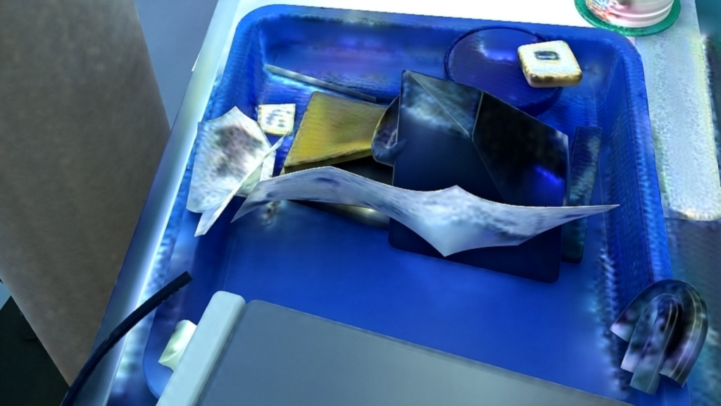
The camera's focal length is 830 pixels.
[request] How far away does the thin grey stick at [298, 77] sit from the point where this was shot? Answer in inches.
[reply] around 19.5 inches
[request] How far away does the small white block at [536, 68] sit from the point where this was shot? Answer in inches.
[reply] around 17.4 inches
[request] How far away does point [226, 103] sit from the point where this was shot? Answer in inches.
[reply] around 17.7 inches
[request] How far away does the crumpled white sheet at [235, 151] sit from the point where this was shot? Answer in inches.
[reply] around 17.0 inches
